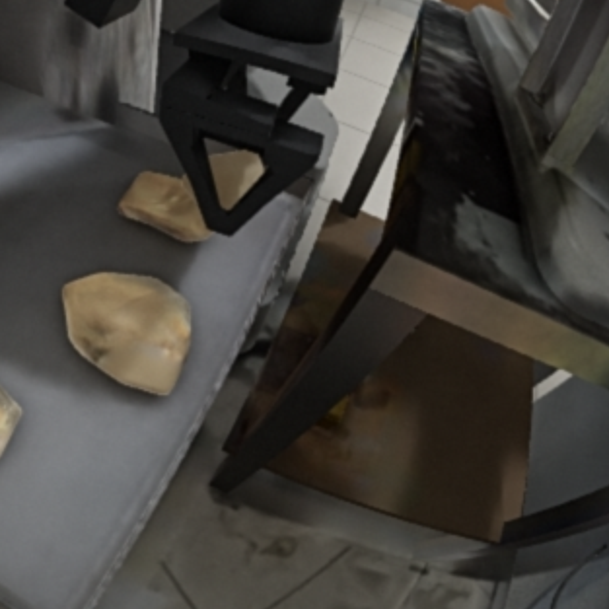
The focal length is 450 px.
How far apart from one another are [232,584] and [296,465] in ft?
1.09

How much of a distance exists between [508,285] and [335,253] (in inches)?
24.26

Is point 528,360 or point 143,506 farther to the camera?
point 528,360

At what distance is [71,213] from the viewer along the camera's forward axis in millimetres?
281

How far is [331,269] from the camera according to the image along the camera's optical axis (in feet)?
2.73

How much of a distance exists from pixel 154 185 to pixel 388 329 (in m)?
0.19

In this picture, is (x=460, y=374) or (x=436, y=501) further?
(x=460, y=374)

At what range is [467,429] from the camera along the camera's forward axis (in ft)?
2.41

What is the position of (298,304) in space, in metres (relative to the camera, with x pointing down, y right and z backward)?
(0.000, -0.010, -0.770)

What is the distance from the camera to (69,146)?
1.025ft

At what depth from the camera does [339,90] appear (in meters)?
1.74

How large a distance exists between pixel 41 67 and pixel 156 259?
0.716ft

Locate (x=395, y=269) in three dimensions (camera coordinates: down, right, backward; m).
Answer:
(-0.018, 0.050, -0.248)

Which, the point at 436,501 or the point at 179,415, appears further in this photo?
the point at 436,501

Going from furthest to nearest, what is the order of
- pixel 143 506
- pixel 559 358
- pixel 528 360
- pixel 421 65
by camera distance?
1. pixel 528 360
2. pixel 421 65
3. pixel 559 358
4. pixel 143 506

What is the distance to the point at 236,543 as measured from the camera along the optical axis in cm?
78.3

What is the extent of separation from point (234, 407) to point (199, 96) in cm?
83.4

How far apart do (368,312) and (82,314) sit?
169 mm

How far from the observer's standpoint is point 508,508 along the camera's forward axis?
2.210ft

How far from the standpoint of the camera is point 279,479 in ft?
2.87

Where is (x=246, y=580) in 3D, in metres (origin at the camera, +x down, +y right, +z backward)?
(0.523, -0.074, -0.751)

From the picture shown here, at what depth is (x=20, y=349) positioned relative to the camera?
0.22 meters

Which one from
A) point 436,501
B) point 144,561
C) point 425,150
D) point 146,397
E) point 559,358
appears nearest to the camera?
point 146,397
